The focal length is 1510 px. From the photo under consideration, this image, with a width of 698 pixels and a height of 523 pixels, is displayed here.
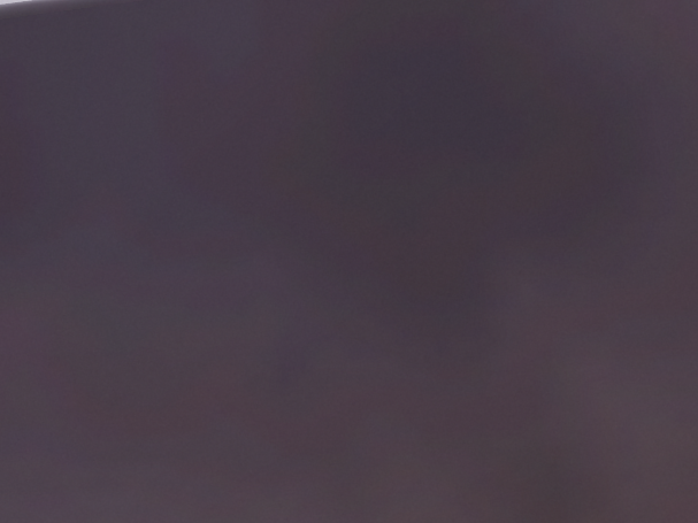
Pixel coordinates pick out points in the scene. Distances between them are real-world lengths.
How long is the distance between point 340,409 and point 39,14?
21 mm

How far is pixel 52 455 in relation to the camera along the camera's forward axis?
6.2 centimetres

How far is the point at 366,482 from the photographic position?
0.061 metres

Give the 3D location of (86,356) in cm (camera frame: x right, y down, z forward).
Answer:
(-1.1, 0.4, 6.2)

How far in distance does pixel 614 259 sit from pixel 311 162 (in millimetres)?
13

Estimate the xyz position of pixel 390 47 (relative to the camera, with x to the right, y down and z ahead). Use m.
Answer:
(0.002, -0.009, 0.061)

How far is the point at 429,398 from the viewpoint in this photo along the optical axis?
6.1 cm

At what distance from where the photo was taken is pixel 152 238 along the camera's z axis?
0.202 ft

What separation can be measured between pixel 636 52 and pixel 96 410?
0.026 m

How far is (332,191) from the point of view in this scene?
0.061 m

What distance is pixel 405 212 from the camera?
61mm

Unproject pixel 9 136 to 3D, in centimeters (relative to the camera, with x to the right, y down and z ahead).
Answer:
(-1.4, -0.5, 6.2)

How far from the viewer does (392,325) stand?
0.061 meters

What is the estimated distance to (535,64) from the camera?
0.061m

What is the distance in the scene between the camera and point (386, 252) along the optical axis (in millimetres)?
61
